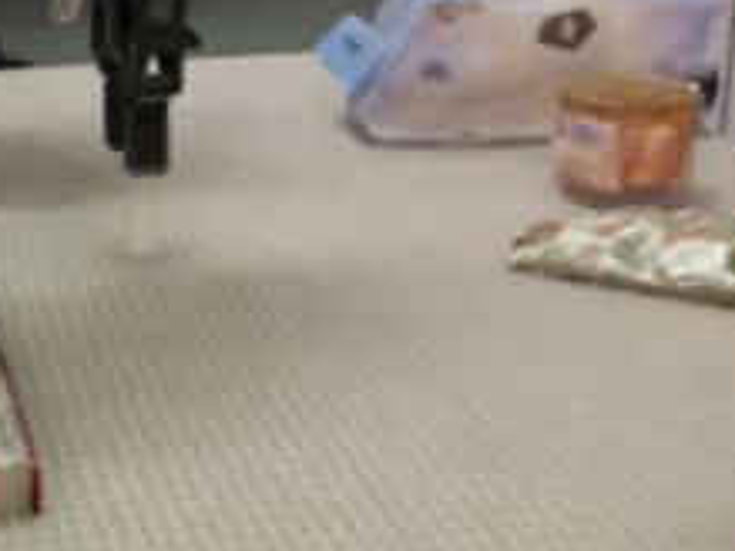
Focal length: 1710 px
camera-to-clear jar @ x=649, y=159 distance (mm): 977
depth reading for the surface at x=508, y=89 (mm): 1109
real distance the surface at x=508, y=89 to the clear jar @ x=649, y=159 (mm): 158
camera proximity the surface at x=283, y=488 vs the light blue tissue pack @ x=656, y=21: surface at x=283, y=488
the surface at x=575, y=250 camera depth (mm): 881
spatial distance the light blue tissue pack @ x=656, y=21 to the surface at x=575, y=250 (mm): 297
camera range to the surface at x=233, y=341 (mm): 779
